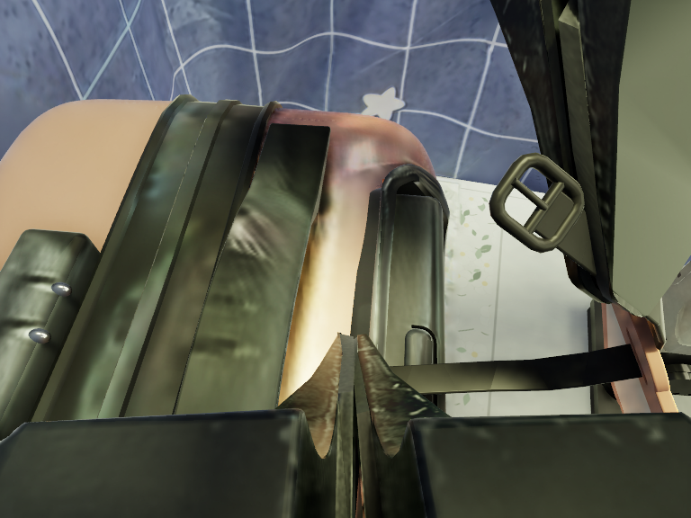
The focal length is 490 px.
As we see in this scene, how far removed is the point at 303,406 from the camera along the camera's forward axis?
0.292 ft

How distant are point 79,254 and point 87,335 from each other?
0.090ft

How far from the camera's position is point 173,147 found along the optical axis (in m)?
0.207

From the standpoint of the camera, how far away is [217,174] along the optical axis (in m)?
0.200

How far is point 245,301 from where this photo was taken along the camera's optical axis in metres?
0.142

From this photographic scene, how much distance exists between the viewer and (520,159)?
9.3 cm

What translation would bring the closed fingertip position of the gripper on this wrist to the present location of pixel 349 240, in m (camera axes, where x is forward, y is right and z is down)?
(0.042, 0.000, -0.028)

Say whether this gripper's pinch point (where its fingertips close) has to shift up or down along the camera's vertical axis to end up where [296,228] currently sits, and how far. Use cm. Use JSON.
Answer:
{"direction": "up", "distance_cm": 3.1}

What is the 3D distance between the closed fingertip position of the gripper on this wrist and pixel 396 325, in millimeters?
27

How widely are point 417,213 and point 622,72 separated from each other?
10.8cm

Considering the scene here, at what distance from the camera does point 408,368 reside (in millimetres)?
148

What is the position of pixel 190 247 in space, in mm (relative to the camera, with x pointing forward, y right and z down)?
(180, -57, -4)

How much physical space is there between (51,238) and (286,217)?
80 mm

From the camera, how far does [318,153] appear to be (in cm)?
19.5

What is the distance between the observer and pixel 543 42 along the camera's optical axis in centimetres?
9.6

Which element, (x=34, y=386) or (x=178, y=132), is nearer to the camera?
(x=34, y=386)

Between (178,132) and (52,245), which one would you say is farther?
(178,132)

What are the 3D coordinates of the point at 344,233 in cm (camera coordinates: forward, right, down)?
(18.5, -0.1, -1.0)

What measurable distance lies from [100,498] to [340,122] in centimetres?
20.7

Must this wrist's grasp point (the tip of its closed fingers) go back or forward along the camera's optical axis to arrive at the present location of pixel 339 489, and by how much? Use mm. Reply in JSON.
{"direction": "back", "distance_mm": 61}

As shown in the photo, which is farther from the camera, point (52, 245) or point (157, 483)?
point (52, 245)

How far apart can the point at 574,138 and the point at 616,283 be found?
2.9 centimetres

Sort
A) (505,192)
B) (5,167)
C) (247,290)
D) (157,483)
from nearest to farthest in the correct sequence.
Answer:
(157,483) < (505,192) < (247,290) < (5,167)

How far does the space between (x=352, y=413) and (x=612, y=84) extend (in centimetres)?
7.4

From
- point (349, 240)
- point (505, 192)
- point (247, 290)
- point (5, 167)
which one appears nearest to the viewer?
point (505, 192)

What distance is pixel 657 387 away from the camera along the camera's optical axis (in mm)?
114

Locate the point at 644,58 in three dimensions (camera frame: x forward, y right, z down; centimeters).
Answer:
(8.4, 5.1, -3.4)
